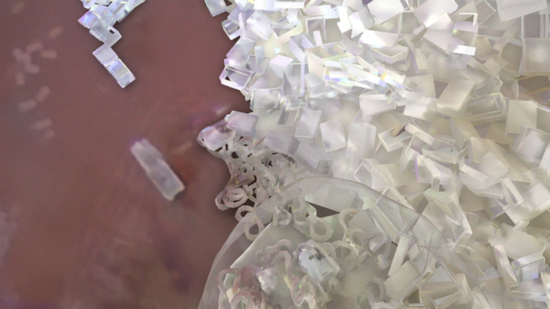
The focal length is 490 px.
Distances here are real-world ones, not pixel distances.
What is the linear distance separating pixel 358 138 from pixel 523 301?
15.3cm

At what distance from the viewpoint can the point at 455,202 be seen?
1.044ft

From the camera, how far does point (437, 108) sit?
1.148ft

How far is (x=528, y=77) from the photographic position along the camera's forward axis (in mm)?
363

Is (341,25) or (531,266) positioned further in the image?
(341,25)

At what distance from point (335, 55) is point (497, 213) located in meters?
0.162

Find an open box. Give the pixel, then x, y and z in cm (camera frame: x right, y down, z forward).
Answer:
(519, 266), at (14.6, 6.7, 29.2)

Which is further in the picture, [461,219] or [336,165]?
[336,165]

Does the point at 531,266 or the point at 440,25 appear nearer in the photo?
the point at 531,266

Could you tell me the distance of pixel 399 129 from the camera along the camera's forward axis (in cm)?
36.1

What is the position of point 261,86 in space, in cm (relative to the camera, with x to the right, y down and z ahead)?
(-1.2, -6.4, 45.5)

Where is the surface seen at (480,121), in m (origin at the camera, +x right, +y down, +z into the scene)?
(0.143, -0.023, 0.340)

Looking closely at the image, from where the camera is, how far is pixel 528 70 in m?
0.350

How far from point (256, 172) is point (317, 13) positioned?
148 millimetres

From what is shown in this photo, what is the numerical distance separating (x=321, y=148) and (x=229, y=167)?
0.287 feet

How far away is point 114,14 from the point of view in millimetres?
541

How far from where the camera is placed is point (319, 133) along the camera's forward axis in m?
0.403

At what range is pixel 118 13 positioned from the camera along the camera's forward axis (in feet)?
1.740
